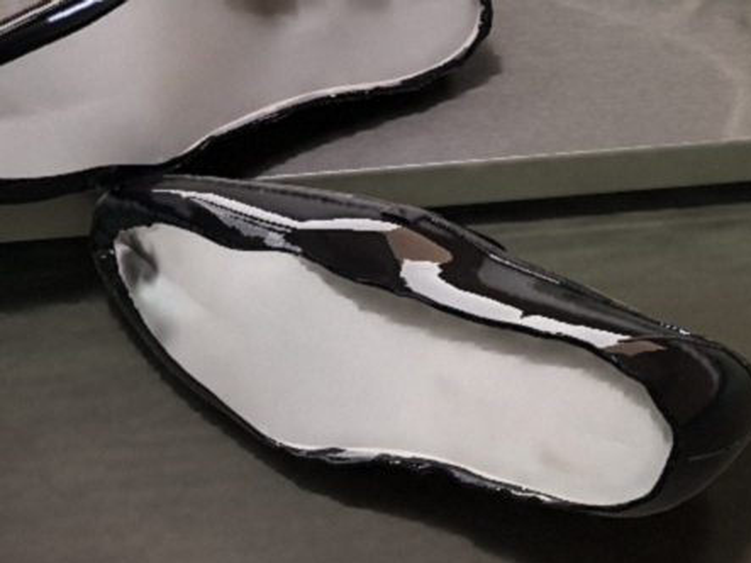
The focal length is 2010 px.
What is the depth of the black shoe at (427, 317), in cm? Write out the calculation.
True size ≈ 9.5 cm
Endpoints: (397, 467), (447, 220)
Apparent size = √((447 - 397)² + (467 - 220)²) = 252 px
Depth = focal length × true size / apparent size = 2010 × 9.5 / 252 = 75.8 cm
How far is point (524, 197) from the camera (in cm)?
84.0
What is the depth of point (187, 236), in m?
0.75
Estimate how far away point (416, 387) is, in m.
0.71
